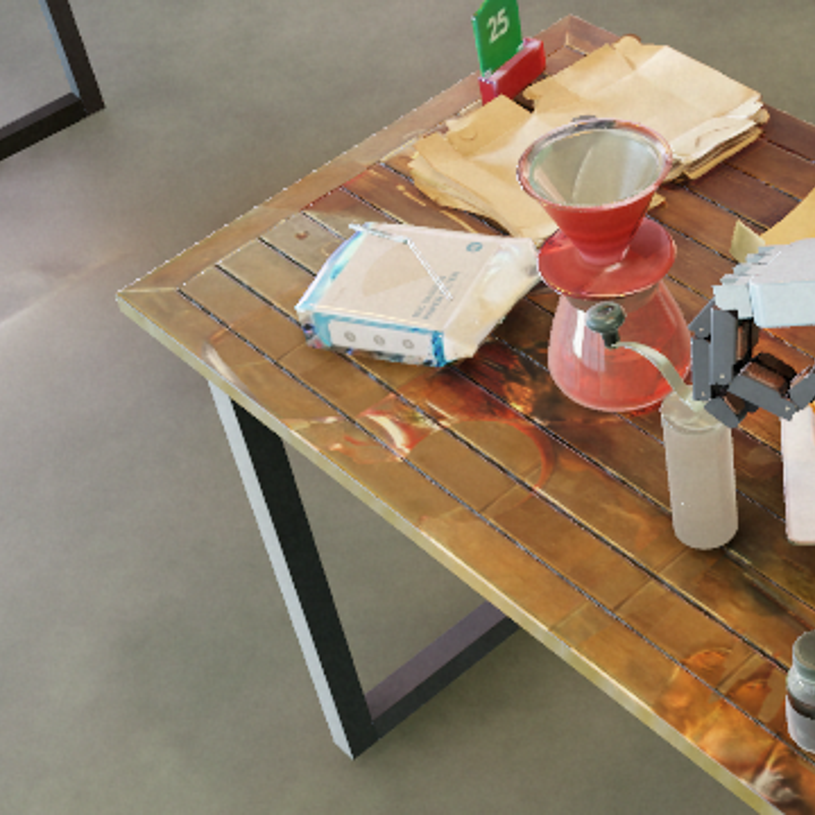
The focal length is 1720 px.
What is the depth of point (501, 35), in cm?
174.6
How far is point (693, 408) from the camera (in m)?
1.215
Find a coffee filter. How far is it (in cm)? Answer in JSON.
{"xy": [596, 175], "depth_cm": 134.6}
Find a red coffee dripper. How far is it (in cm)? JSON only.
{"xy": [621, 245], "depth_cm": 132.6}
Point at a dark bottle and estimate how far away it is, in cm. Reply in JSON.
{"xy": [811, 714], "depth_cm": 111.6}
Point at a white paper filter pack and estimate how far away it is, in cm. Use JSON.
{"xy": [352, 286], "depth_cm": 151.0}
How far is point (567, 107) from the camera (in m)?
1.721
